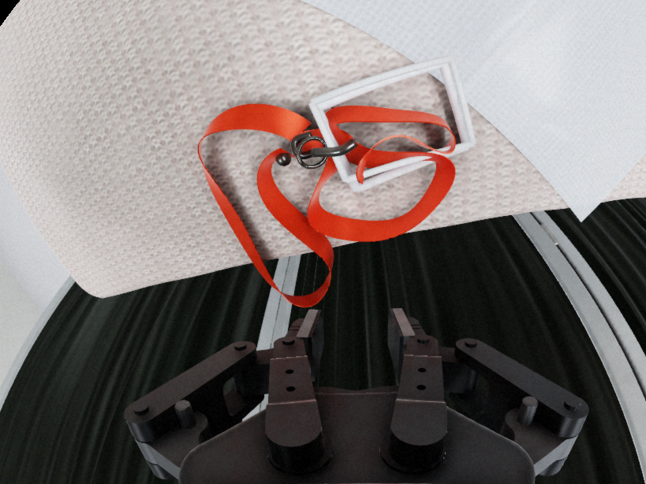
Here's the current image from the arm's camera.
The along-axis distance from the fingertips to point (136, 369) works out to 0.19 m.
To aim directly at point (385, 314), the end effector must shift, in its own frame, down.
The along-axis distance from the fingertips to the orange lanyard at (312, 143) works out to 0.01 m.
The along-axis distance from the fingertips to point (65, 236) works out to 0.05 m.
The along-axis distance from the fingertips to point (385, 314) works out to 0.25 m.
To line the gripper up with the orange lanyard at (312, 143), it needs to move 0.02 m left.
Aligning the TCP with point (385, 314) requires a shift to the right.
